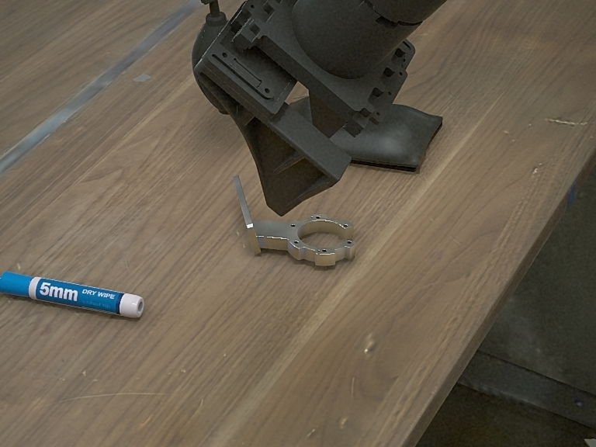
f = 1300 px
Q: Distance from the surface at 488,174 to the surface at 96,330?
A: Around 0.376 meters.
Q: Distance from the surface at 391,266 to the surface at 590,169?
A: Around 0.245 meters.
Q: Distance from the surface at 199,320 to the surface at 248,13?
A: Around 0.353 meters.
